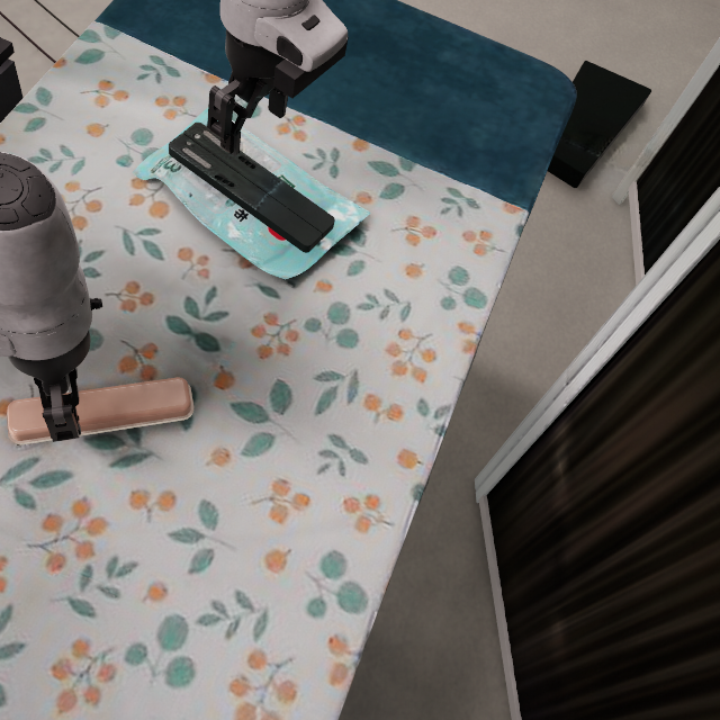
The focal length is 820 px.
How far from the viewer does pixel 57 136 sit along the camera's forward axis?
1.096m

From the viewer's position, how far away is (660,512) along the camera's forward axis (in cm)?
104.7

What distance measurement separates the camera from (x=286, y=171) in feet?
3.637

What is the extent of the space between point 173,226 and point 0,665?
550 mm

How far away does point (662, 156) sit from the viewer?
202.1cm

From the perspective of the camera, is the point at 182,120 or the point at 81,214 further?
the point at 182,120

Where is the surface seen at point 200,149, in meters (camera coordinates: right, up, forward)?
(-0.209, 0.277, 1.074)

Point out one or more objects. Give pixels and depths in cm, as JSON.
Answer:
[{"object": "flat black bar", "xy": [284, 201], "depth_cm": 105.7}, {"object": "pink bar", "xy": [101, 410], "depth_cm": 89.5}]

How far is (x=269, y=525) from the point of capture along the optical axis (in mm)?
891

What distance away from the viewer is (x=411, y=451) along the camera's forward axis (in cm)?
96.2

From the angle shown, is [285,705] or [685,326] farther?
[685,326]

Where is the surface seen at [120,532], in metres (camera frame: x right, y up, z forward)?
(-0.251, -0.182, 0.860)

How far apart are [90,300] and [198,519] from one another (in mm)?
282

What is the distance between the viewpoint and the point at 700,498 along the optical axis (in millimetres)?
964

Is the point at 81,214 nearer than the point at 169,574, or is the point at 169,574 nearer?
the point at 169,574

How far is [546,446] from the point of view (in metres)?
1.406

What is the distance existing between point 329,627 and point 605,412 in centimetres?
56.0

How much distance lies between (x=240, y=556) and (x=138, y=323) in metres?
0.309
